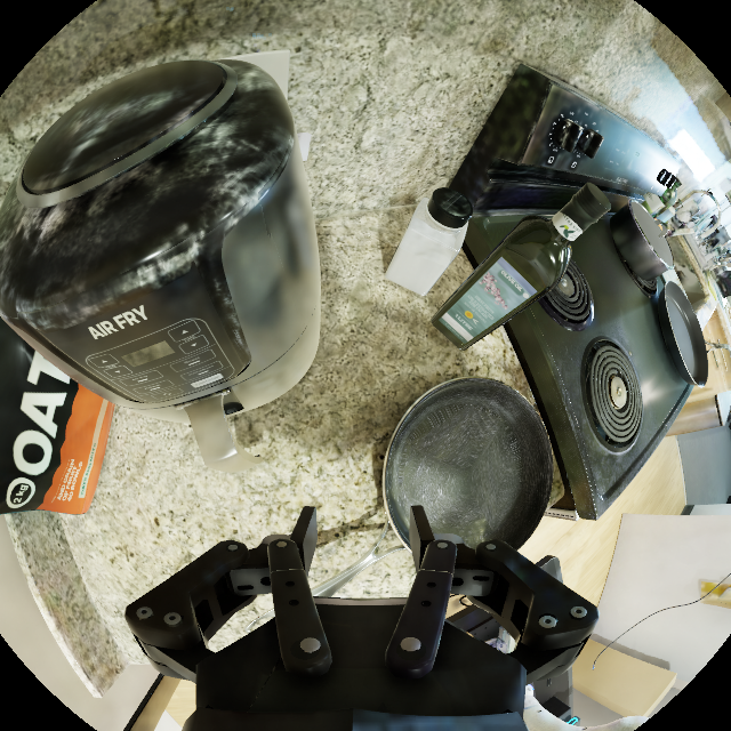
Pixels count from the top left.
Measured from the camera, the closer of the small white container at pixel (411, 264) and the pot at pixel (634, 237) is the small white container.
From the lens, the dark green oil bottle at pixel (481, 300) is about 0.355 m away.
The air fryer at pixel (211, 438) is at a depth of 0.217 m.
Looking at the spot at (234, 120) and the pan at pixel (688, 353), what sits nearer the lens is the spot at (234, 120).
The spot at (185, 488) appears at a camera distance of 0.339 m.
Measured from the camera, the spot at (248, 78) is 0.128 m away.
